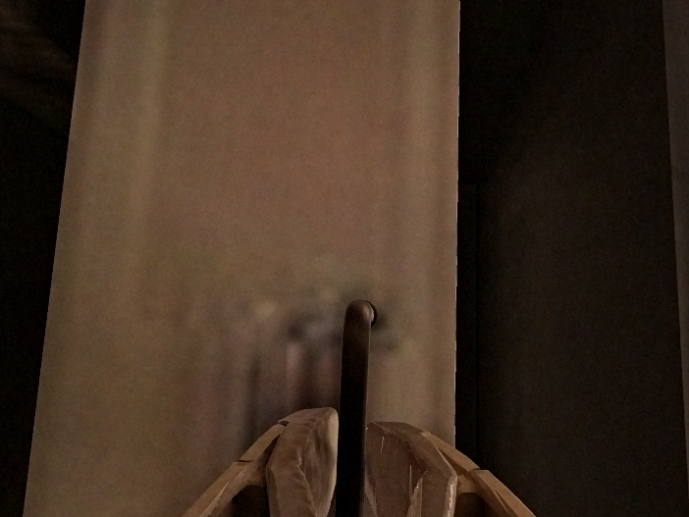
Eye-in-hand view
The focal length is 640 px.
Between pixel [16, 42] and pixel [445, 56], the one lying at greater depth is pixel [16, 42].
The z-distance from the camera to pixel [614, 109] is 30.7 centimetres.
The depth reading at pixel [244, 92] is 23.2 centimetres.
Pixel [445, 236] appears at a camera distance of 21.6 centimetres.
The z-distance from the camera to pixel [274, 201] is 22.4 centimetres.
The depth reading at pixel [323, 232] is 22.0 centimetres.
